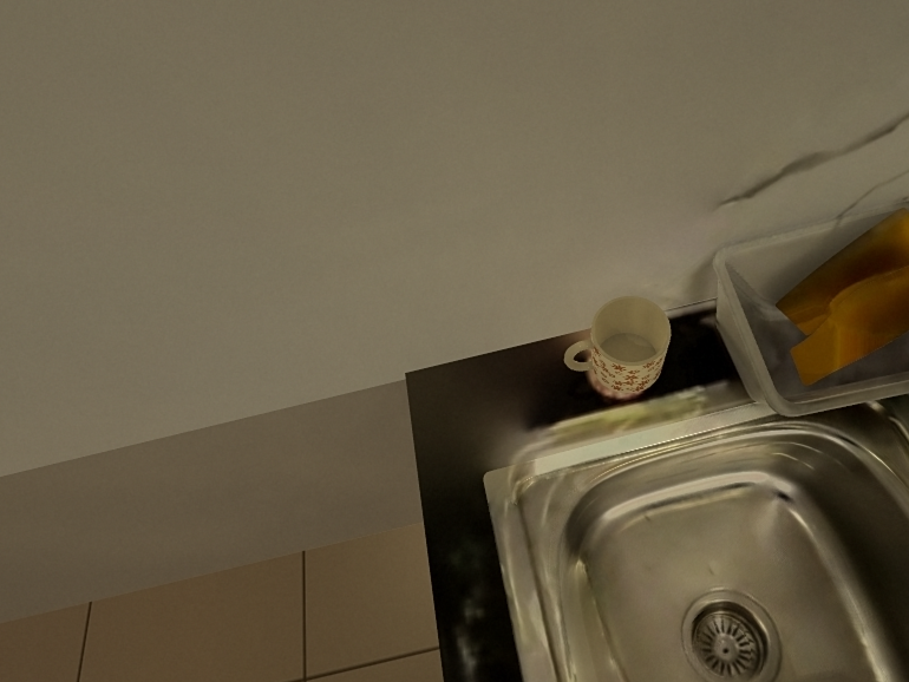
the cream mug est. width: 83 mm.
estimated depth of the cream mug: 591 mm.
